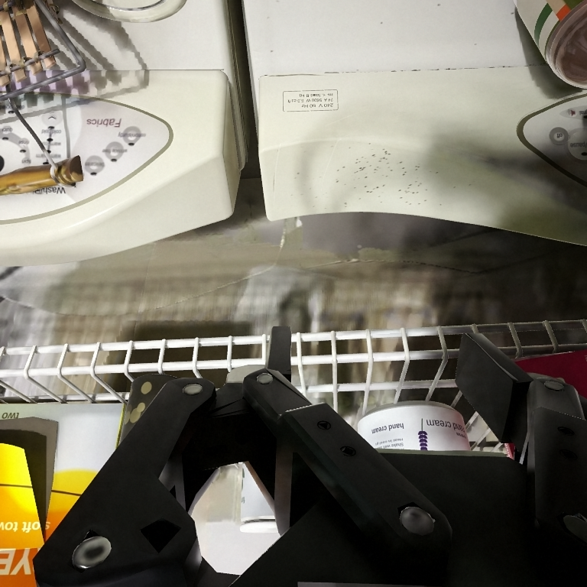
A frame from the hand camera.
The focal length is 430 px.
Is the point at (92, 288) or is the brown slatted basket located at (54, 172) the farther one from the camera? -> The point at (92, 288).
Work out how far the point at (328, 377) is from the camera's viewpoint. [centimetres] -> 65.0 cm.
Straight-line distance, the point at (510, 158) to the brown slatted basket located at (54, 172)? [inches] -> 17.2 in.
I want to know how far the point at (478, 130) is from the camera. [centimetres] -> 42.9 cm.
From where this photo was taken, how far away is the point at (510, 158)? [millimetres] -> 423 mm.
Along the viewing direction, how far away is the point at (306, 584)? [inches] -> 2.4 in.
